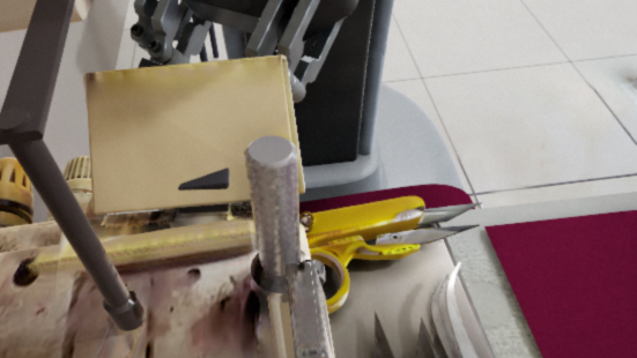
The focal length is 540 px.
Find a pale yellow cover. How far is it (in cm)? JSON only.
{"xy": [189, 119], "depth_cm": 14.1}
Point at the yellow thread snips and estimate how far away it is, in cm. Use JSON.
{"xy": [334, 232], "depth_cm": 23.6}
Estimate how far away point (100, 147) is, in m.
0.14
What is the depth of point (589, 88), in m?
1.46
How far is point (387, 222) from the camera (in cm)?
23.8
